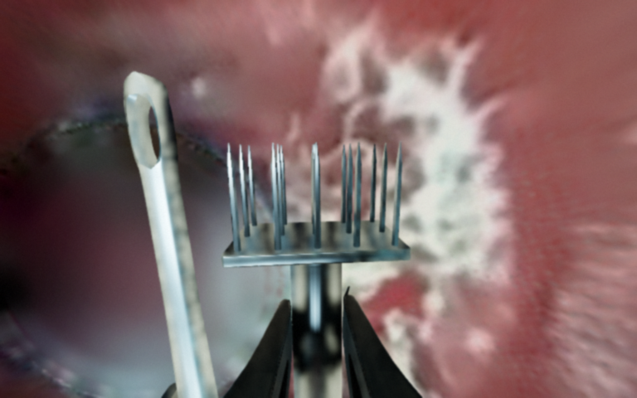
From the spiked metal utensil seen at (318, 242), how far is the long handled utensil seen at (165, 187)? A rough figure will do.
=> approximately 10 centimeters
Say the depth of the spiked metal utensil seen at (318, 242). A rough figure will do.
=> approximately 7 centimeters
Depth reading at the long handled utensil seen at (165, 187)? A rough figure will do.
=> approximately 12 centimeters
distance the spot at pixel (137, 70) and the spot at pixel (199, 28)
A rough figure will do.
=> approximately 4 centimeters
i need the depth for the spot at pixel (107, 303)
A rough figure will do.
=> approximately 15 centimeters
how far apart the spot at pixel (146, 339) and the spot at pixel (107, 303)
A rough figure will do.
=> approximately 3 centimeters
